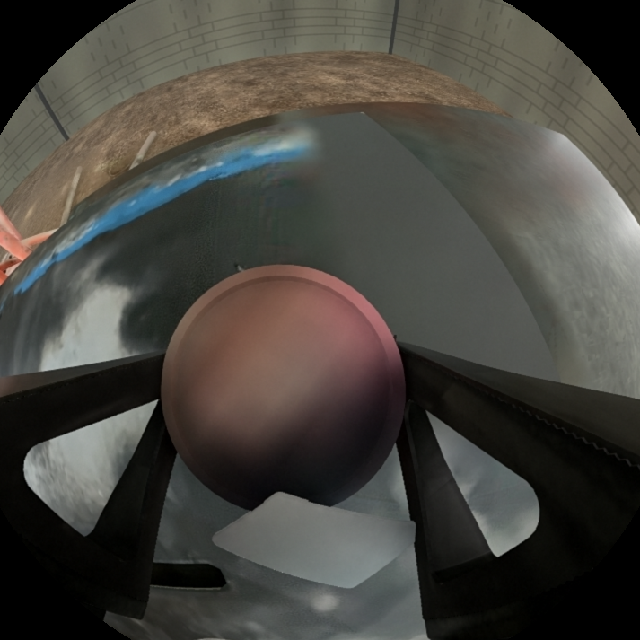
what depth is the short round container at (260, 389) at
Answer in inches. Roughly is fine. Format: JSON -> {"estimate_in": 2}
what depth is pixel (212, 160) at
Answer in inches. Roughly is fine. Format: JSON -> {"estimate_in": 7}
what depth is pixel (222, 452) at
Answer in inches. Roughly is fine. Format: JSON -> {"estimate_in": 2}
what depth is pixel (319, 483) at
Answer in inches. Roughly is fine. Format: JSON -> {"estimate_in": 2}
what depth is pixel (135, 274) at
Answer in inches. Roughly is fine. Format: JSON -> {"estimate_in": 6}
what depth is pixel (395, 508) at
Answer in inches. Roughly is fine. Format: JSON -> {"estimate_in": 4}
